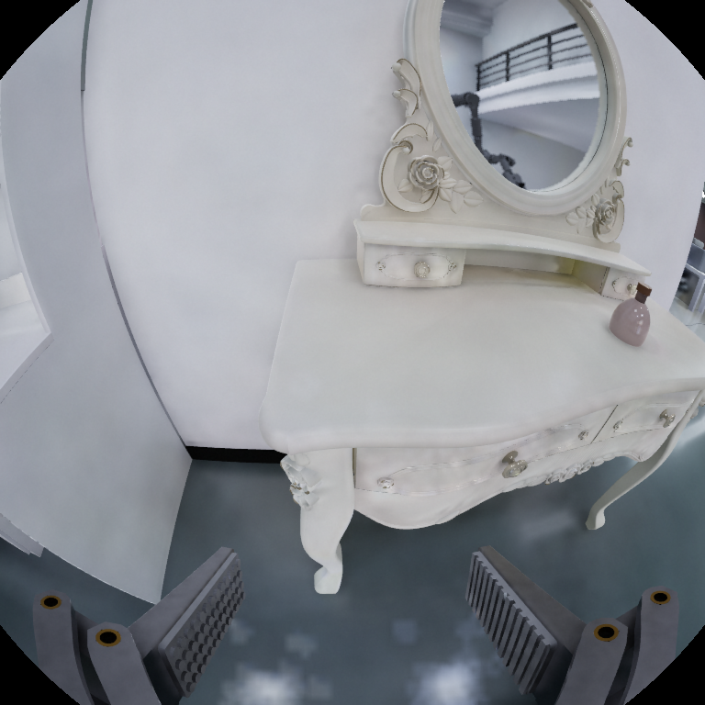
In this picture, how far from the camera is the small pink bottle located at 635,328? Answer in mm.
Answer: The camera is 356 millimetres from the small pink bottle located at 635,328.
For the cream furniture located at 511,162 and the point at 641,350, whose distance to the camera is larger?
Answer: The cream furniture located at 511,162, by depth.
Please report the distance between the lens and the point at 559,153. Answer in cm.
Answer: Roughly 47 centimetres.
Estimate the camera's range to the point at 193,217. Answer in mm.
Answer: Somewhere near 560 millimetres.
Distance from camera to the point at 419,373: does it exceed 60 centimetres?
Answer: no
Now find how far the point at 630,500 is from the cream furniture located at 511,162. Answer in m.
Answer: They're about 1.34 metres apart.
